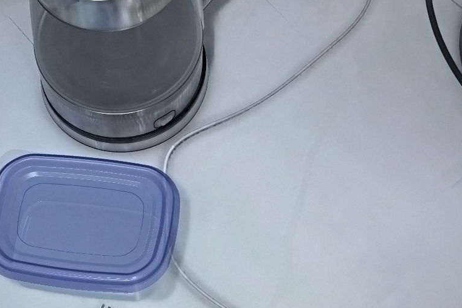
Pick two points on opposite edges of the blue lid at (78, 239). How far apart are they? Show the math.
Real span ≈ 11.7 cm
Edges: (72, 289), (89, 157)
Span in pixels = √((89 - 72)² + (289 - 157)²) = 133 px
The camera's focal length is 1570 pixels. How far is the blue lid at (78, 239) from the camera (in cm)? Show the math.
Depth = focal length × real span / span in pixels = 1570 × 11.7 / 133 = 138.1 cm
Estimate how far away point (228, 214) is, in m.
1.399
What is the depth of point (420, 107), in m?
1.438
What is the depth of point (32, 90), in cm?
146.7
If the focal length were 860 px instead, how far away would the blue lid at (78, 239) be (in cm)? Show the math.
Depth = focal length × real span / span in pixels = 860 × 11.7 / 133 = 75.7 cm
